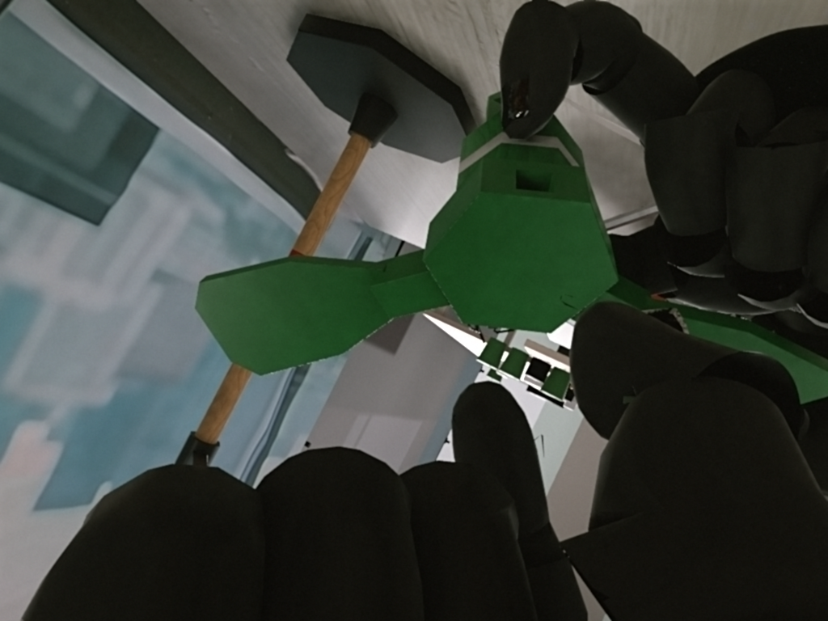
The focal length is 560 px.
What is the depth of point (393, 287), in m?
0.150
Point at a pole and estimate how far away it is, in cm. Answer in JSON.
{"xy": [378, 82], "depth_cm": 37.7}
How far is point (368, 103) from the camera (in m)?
0.401
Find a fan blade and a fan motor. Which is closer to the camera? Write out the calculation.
Fan blade: at (275, 296), depth ≈ 16.7 cm
Fan motor: at (517, 213), depth ≈ 12.6 cm
Depths: 12.6 < 16.7
Closer: fan motor
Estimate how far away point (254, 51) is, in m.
0.473
